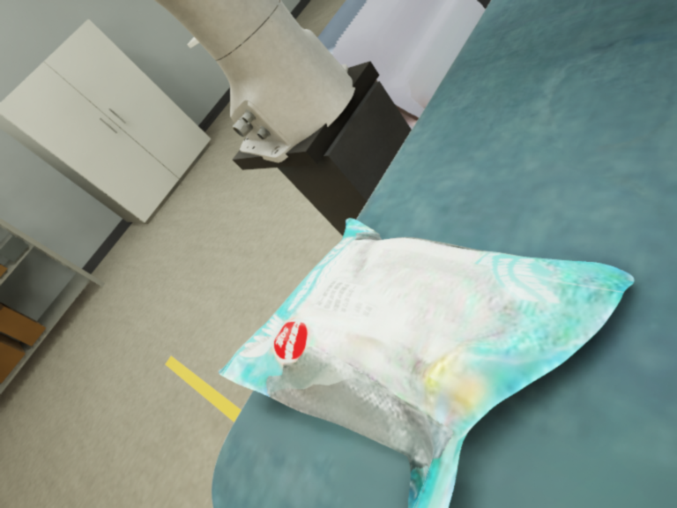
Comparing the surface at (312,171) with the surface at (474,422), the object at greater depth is the surface at (312,171).
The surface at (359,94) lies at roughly 24.6 in from the camera.
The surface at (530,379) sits 9.3 in from the camera.
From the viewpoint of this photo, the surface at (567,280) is 10.1 in away.
